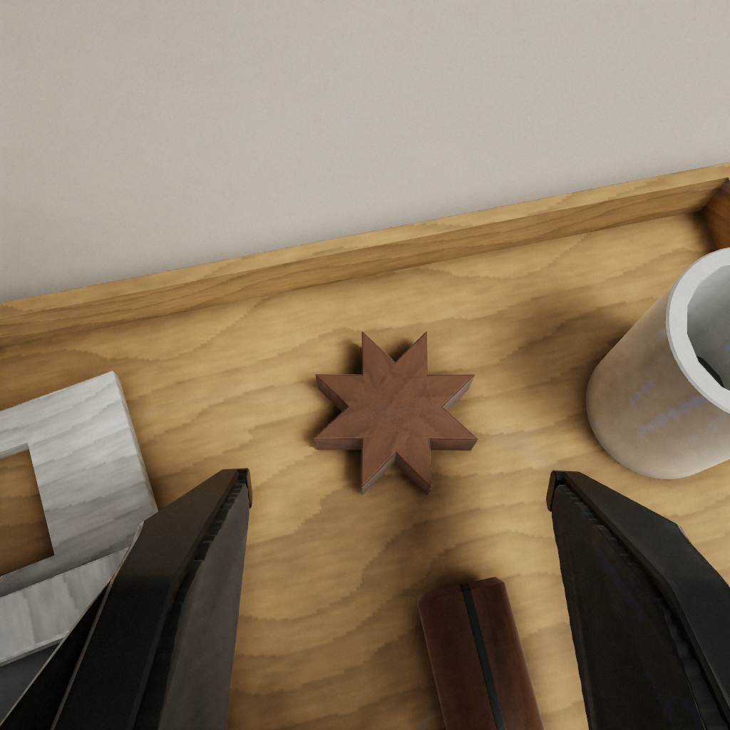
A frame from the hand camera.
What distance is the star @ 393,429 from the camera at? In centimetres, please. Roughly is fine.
11 centimeters
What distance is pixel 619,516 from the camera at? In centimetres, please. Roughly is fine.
7 centimeters
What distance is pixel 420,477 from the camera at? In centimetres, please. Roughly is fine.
11 centimeters
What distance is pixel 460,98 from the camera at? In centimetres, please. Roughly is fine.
14 centimeters
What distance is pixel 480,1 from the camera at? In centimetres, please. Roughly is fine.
15 centimeters
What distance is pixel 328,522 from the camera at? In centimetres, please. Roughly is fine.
11 centimeters
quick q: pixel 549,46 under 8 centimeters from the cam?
no
